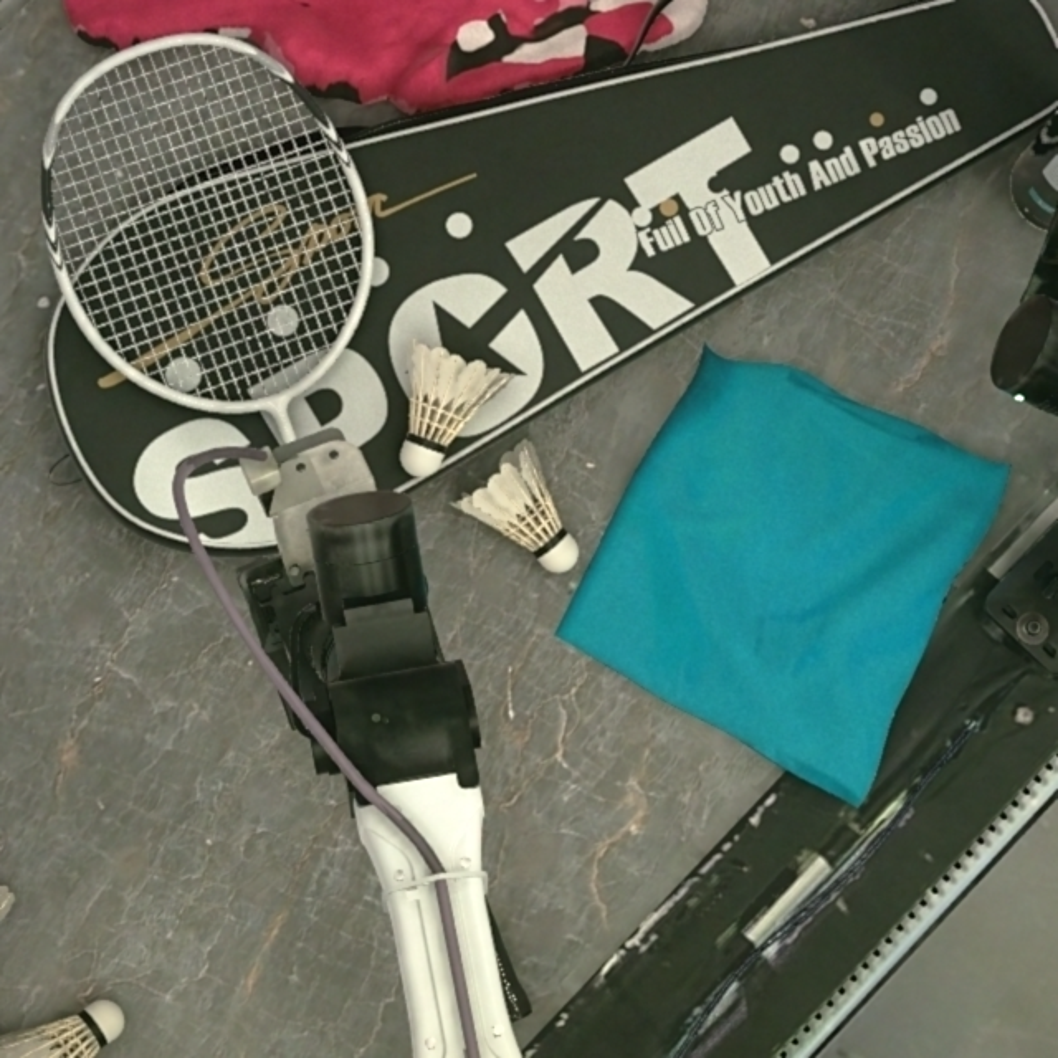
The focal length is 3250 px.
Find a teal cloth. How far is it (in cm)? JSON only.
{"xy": [726, 561], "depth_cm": 210.7}
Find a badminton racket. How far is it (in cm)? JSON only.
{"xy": [270, 405], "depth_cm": 204.6}
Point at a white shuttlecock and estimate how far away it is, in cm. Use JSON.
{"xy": [514, 488], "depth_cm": 206.1}
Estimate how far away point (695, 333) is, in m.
2.14
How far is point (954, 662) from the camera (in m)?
2.11
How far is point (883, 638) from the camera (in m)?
2.10
